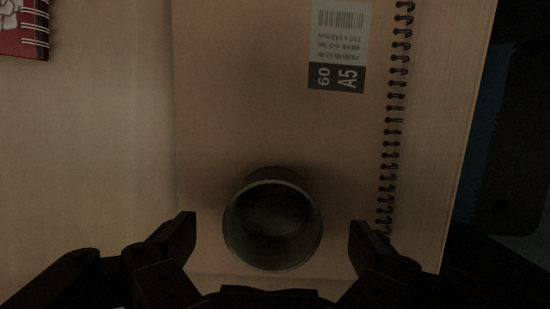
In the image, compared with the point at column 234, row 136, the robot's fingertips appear lower.
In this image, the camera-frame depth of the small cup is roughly 180 millimetres.
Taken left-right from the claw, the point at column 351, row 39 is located 50 millimetres right.
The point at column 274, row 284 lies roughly 86 millimetres from the fingertips.
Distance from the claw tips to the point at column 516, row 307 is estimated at 345 millimetres.
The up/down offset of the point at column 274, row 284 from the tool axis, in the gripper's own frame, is 71 millimetres down.
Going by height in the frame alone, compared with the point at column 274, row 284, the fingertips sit higher.
